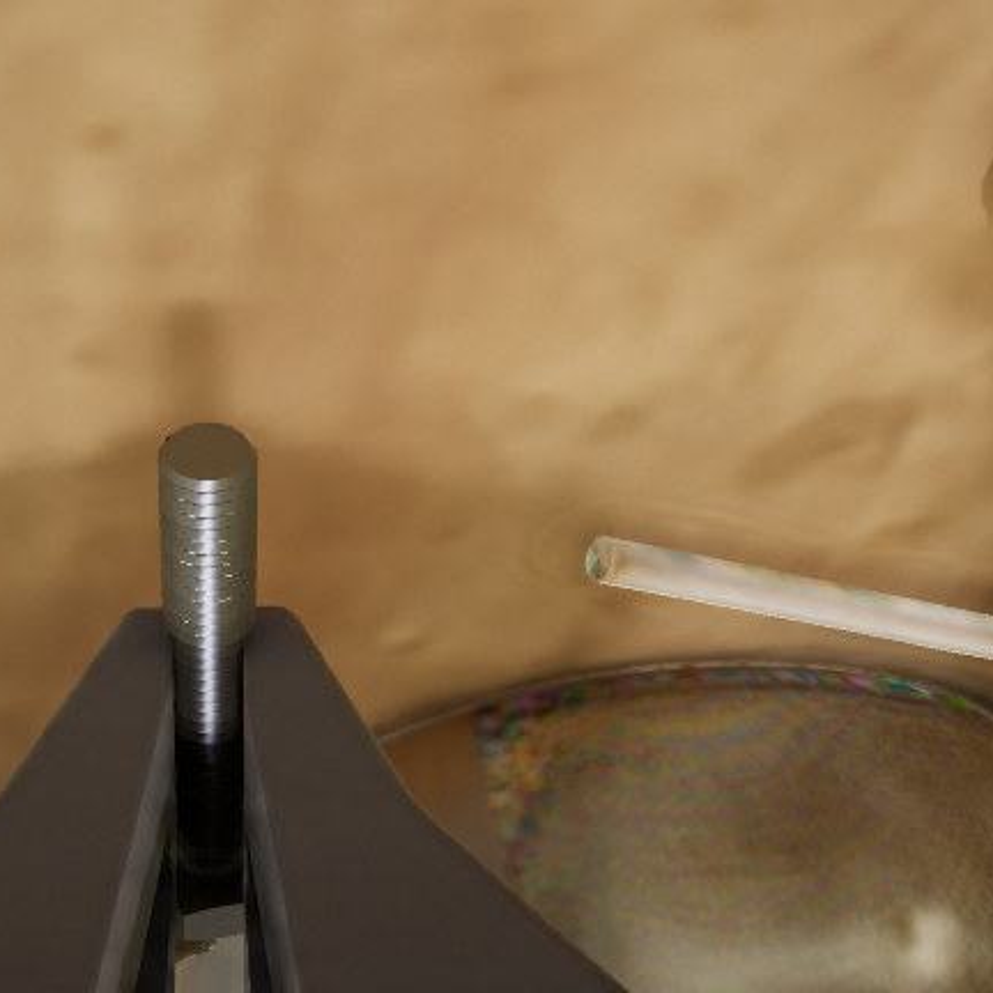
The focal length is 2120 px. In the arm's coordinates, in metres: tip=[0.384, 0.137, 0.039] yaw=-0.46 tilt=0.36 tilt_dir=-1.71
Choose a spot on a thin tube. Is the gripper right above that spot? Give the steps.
Thin tube: pixel (647, 566)
Going straight down, the gripper lands at: (135, 90)
Offset right in the image ≈ 0.053 m
Offset up in the image ≈ -0.074 m
Image right, in the arm's axes = (cos(yaw), sin(yaw)) = (cos(-0.46), sin(-0.46)) = (0.896, -0.444)
Image up, in the arm's axes = (-sin(yaw), cos(yaw)) = (0.444, 0.896)
Move = offset right × image right + offset up × image up = 0.053 × (0.896, -0.444) + (-0.074) × (0.444, 0.896) = (0.015, -0.090) m
Target = tip + move = (0.384, 0.137) + (0.015, -0.090) = (0.399, 0.047) m
Distance to move = √(0.015² + (-0.090)²) = 0.091 m
Lined up (within 0.02 m)? 0.091 ≥ 0.02, so no
